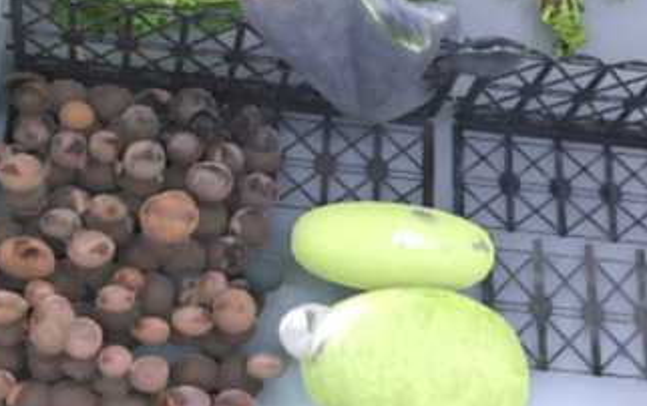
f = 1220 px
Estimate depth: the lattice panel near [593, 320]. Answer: It's about 1003 millimetres away.
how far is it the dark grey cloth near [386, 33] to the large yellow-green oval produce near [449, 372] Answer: About 244 millimetres apart.
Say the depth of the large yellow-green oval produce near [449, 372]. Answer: Its depth is about 843 millimetres.
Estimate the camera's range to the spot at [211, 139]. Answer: It's about 974 millimetres away.
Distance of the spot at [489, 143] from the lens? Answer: Close to 1052 millimetres.
